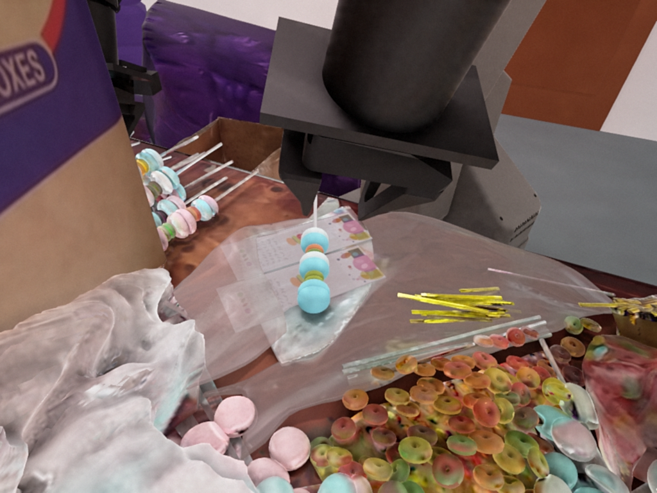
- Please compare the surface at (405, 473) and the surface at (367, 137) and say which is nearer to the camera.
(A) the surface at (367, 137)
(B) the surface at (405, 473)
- A
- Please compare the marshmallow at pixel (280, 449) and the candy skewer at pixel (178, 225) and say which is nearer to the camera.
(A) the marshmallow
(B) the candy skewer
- A
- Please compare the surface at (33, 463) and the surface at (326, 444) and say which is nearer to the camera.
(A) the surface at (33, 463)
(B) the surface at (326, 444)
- A
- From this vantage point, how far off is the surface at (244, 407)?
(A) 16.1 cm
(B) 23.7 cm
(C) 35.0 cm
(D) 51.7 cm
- B
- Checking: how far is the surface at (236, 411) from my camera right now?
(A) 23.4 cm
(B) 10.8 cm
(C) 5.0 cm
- A
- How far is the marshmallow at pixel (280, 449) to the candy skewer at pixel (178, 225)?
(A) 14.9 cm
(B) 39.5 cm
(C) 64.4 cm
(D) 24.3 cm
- D
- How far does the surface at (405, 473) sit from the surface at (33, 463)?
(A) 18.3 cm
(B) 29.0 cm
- A
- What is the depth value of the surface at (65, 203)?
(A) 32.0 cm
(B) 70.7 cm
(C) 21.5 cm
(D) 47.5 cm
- C
